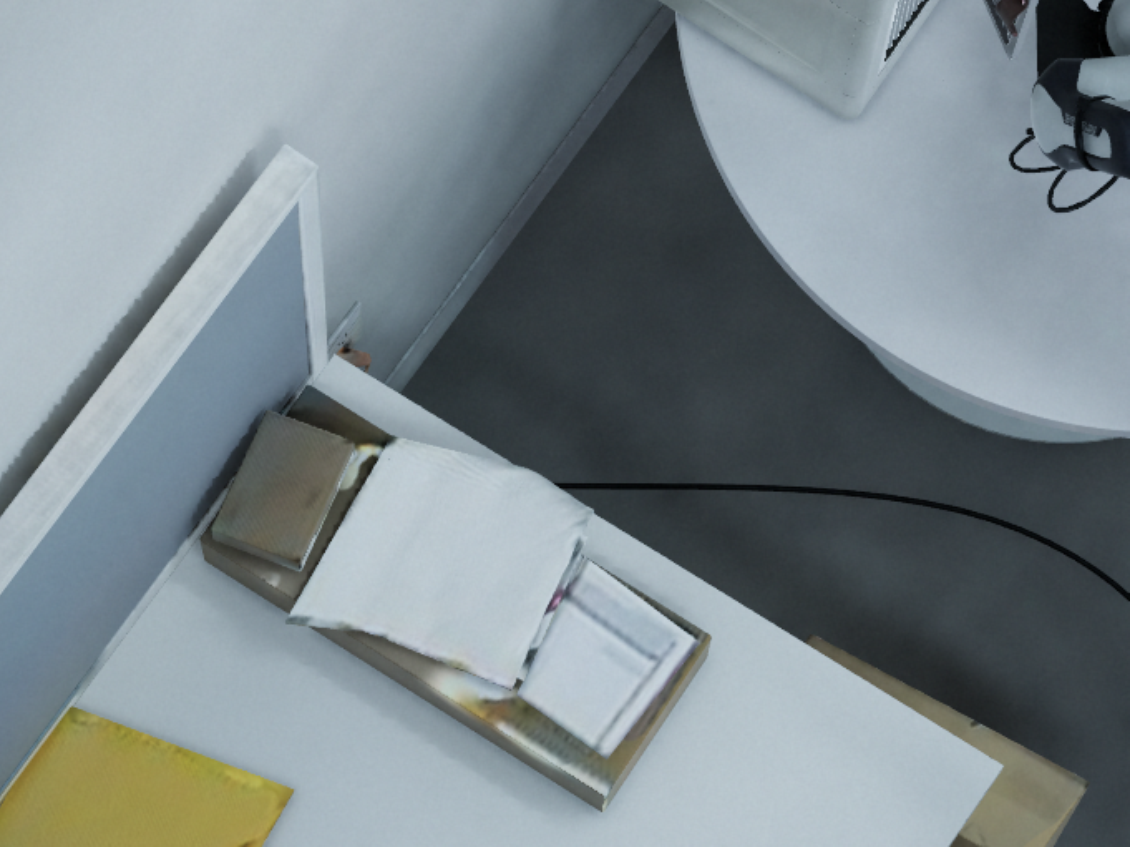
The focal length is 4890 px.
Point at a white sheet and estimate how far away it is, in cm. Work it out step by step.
Pixel: (455, 533)
Edge pixels: (345, 517), (545, 609)
Size in pixels = √((545 − 345)² + (609 − 517)²) = 220 px
True size ≈ 20.4 cm
Depth = focal length × true size / size in pixels = 4890 × 20.4 / 220 = 453.4 cm
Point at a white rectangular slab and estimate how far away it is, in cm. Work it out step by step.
Pixel: (591, 690)
Edge pixels: (552, 720), (642, 599)
Size in pixels = √((642 − 552)² + (720 − 599)²) = 151 px
True size ≈ 14.0 cm
Depth = focal length × true size / size in pixels = 4890 × 14.0 / 151 = 453.4 cm
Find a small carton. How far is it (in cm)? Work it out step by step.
Pixel: (274, 495)
Edge pixels: (253, 554), (312, 426)
Size in pixels = √((312 − 253)² + (554 − 426)²) = 141 px
True size ≈ 12.9 cm
Depth = focal length × true size / size in pixels = 4890 × 12.9 / 141 = 447.4 cm
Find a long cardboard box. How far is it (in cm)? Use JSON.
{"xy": [485, 705], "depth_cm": 447.4}
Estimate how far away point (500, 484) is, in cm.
451.8
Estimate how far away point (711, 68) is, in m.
4.745
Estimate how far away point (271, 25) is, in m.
3.966
